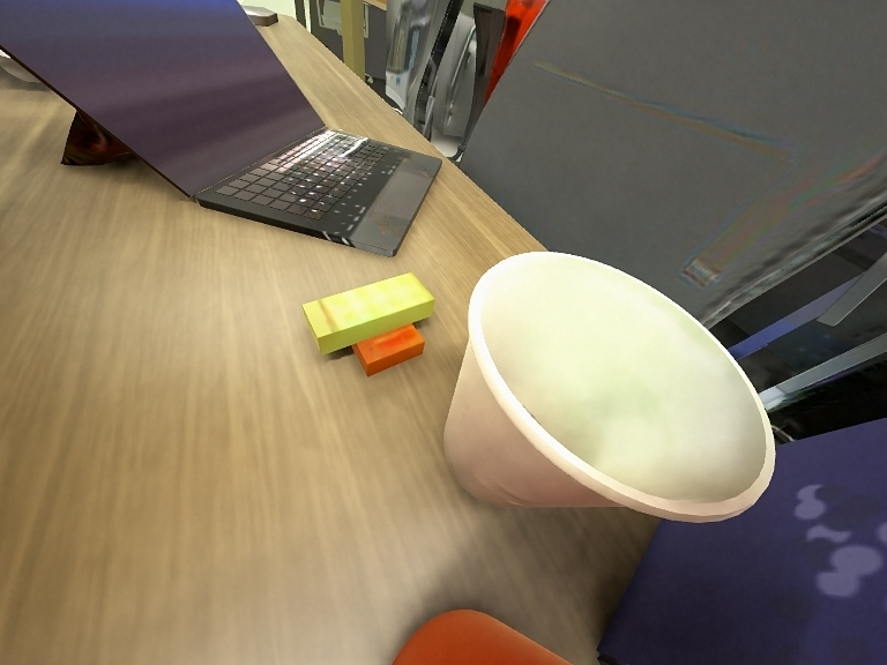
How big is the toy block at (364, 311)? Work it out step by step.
True span ≈ 8.2 cm
Opposite edges: (310, 330), (428, 291)
Span in the image = √((428 - 310)² + (330 - 291)²) = 124 px
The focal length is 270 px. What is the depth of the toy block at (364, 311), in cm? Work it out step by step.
Depth = focal length · true span / span in the image = 270 · 8.2 / 124 = 17.9 cm
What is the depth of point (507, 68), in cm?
40.2
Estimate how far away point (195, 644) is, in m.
0.100
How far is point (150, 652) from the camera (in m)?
0.097
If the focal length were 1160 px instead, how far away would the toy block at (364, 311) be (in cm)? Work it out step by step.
Depth = focal length · true span / span in the image = 1160 · 8.2 / 124 = 76.7 cm
